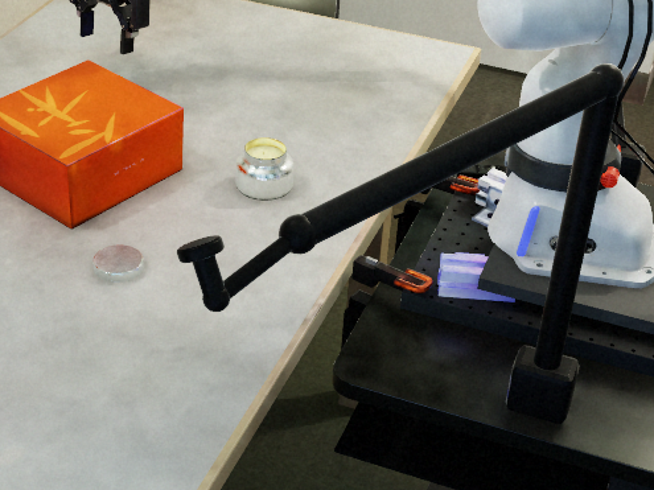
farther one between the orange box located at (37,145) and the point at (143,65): point at (143,65)
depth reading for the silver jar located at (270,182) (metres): 1.7
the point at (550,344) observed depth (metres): 1.4
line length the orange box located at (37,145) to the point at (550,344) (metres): 0.7
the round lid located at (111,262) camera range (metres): 1.6
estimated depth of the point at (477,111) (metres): 3.5
